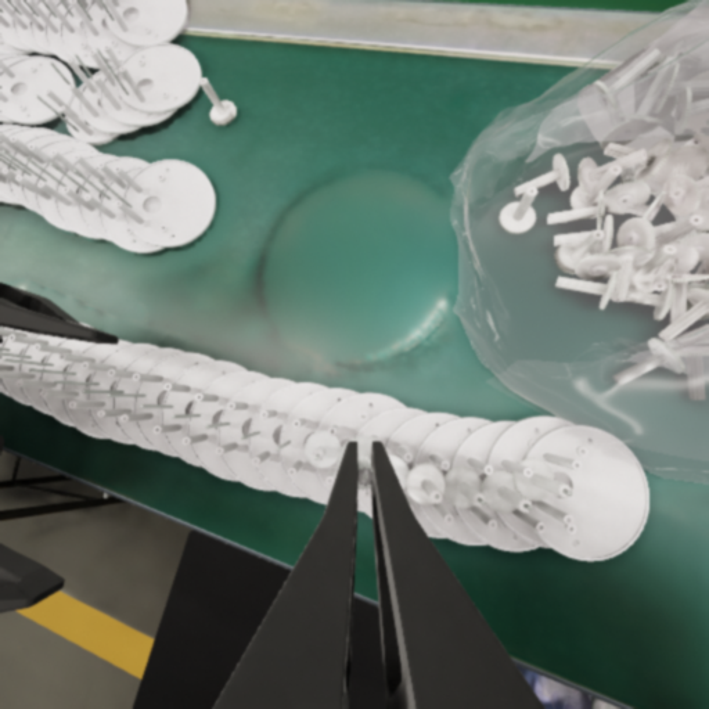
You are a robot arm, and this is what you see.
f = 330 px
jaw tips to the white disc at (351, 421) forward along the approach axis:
5.5 centimetres.
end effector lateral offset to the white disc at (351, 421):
0.6 centimetres left.
